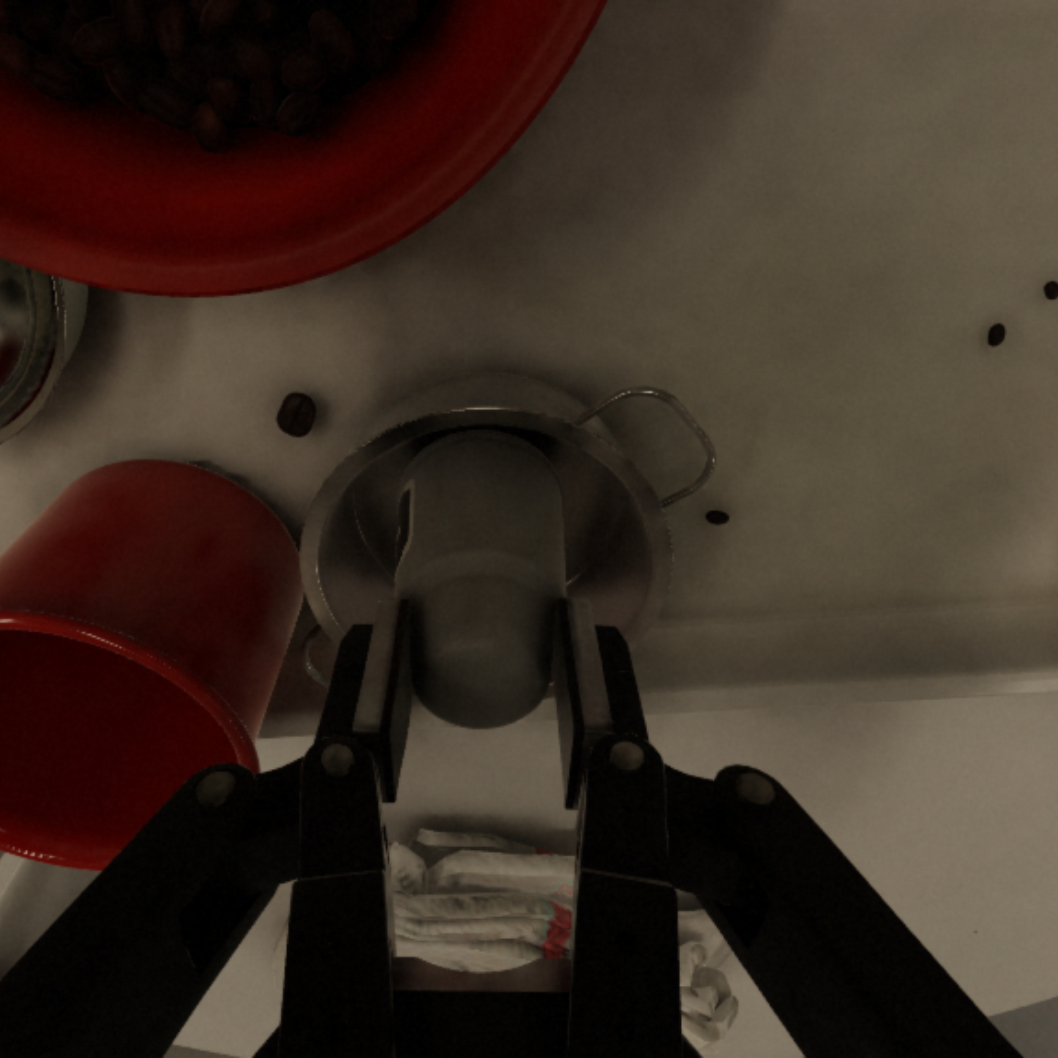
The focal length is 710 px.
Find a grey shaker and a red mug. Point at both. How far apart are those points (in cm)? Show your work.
Grey shaker: at (476, 491), depth ≈ 16.5 cm
Red mug: at (144, 586), depth ≈ 16.6 cm
Gap in the image plane ≈ 8.1 cm
Depth gap = 16.6 − 16.5 = 0.1 cm
Distance = √(gap in the image plane² + depth gap²) = √(8.1² + 0.1²) = 8.1 cm
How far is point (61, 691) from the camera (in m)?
0.218
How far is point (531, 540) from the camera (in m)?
0.156
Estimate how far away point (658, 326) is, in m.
0.191
